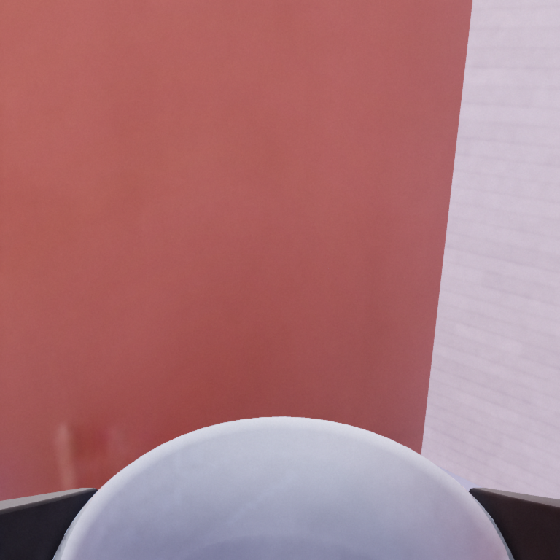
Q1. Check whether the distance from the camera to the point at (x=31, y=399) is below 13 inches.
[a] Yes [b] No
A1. b

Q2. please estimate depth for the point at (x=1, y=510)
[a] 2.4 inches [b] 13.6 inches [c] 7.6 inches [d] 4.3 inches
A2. a

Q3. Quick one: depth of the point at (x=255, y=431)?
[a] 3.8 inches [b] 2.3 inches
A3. a

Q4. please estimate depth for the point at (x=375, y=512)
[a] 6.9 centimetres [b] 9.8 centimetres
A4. b

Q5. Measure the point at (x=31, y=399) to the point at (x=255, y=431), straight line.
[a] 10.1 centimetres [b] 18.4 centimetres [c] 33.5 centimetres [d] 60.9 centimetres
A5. d

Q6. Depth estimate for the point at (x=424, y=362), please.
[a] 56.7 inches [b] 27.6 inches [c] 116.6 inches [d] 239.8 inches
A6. a

